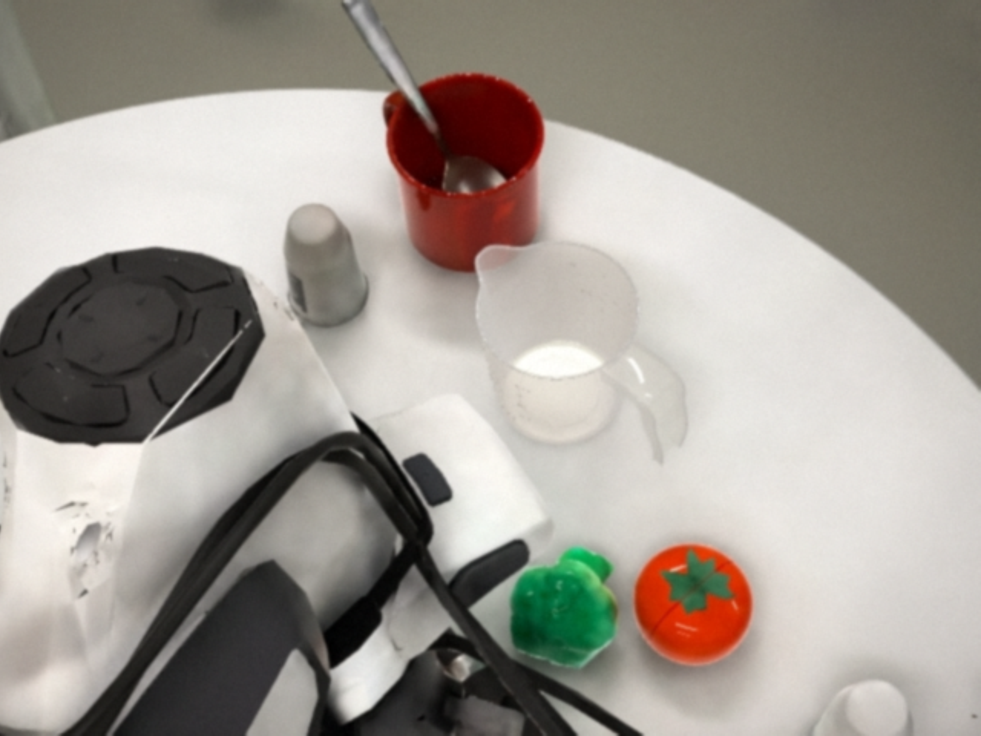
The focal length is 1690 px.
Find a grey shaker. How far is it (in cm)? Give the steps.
Position in the image: (313, 290)
Endpoints: (285, 269), (358, 261)
Size in the image = sqrt((358 - 285)^2 + (269 - 261)^2) = 73 px
Real size ≈ 4.1 cm
Distance = focal length * real size / size in the image = 1690 * 4.1 / 73 = 94.9 cm
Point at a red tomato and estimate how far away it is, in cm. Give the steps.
Position in the image: (708, 588)
Endpoints: (692, 544), (692, 665)
Size in the image = 665 - 544 = 121 px
Real size ≈ 5.8 cm
Distance = focal length * real size / size in the image = 1690 * 5.8 / 121 = 81.0 cm
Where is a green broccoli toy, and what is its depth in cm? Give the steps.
Position in the image: (564, 601)
Endpoints: (561, 555), (566, 666)
Size in the image = sqrt((566 - 561)^2 + (666 - 555)^2) = 111 px
Real size ≈ 5.6 cm
Distance = focal length * real size / size in the image = 1690 * 5.6 / 111 = 85.3 cm
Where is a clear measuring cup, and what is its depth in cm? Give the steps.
Position in the image: (584, 338)
Endpoints: (571, 242), (587, 438)
Size in the image = sqrt((587 - 571)^2 + (438 - 242)^2) = 197 px
Real size ≈ 10.5 cm
Distance = focal length * real size / size in the image = 1690 * 10.5 / 197 = 90.1 cm
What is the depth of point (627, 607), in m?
0.856
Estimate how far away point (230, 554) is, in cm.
41.1
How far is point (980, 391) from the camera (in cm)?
89.8
